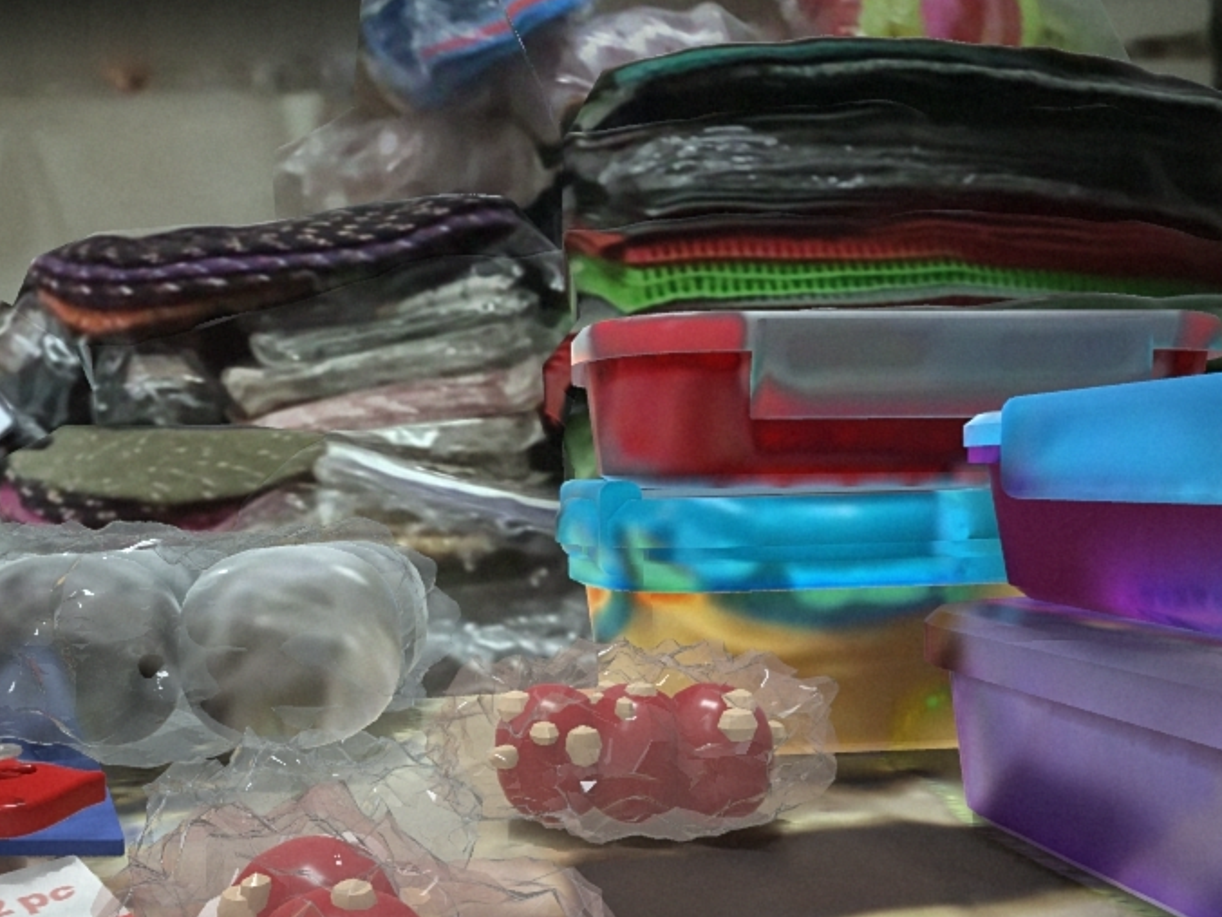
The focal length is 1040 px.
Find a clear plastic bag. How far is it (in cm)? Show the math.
Pixel: (613, 727)
Edges: (425, 747), (835, 730)
Apparent size = sqrt((835 - 425)**2 + (747 - 730)**2) = 410 px
Real size ~ 9.2 cm
Distance = focal length * real size / apparent size = 1040 * 9.2 / 410 = 23.3 cm
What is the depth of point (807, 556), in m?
0.28
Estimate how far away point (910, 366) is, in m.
0.27
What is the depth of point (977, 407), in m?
0.28
